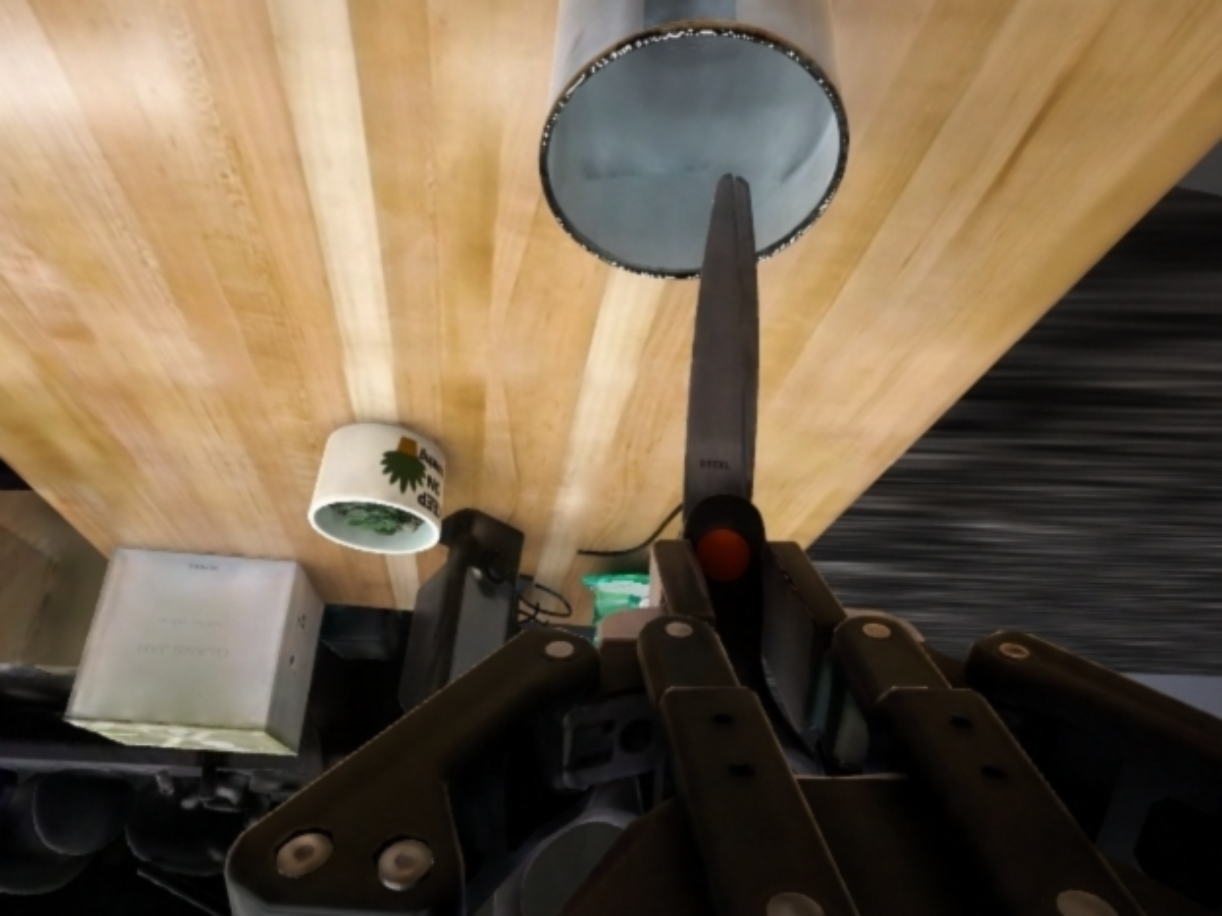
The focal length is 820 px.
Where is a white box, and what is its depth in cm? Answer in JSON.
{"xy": [148, 681], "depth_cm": 67.1}
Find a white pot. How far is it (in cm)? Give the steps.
Position in the image: (385, 489)
Edge pixels: (319, 472), (443, 503)
Size in the image = √((443 - 319)² + (503 - 472)²) = 128 px
Actual size ≈ 7.6 cm
Depth = focal length × actual size / size in the image = 820 × 7.6 / 128 = 48.7 cm
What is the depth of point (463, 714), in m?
0.102
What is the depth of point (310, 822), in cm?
8.3
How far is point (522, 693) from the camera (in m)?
0.107
